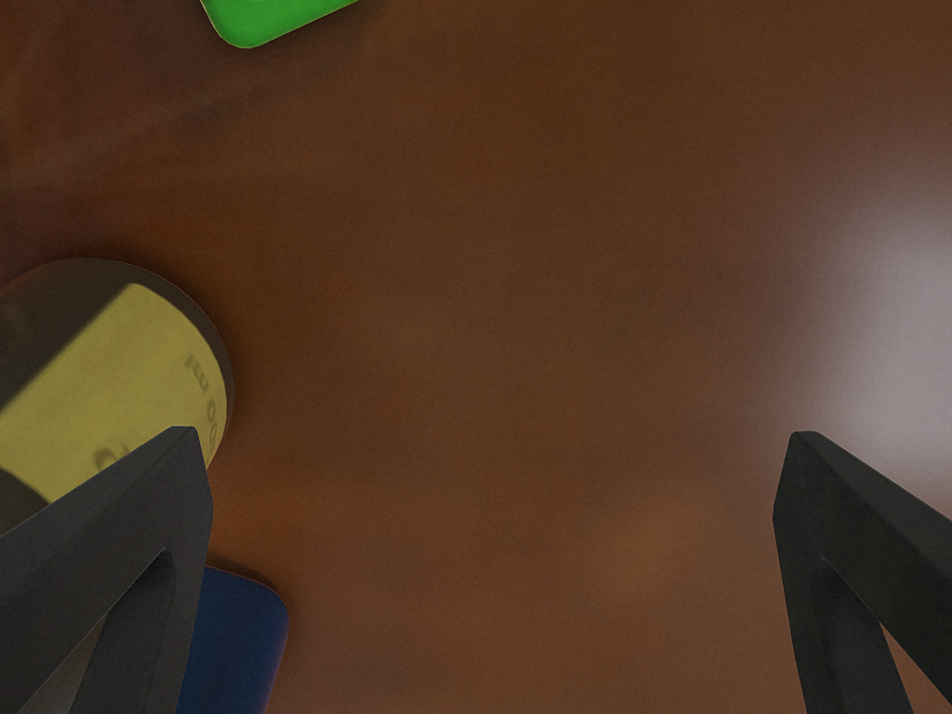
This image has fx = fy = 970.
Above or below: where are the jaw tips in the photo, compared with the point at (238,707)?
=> above
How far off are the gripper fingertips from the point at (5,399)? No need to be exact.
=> 0.12 metres
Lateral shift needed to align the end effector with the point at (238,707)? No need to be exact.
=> 0.07 metres left
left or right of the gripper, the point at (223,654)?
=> left
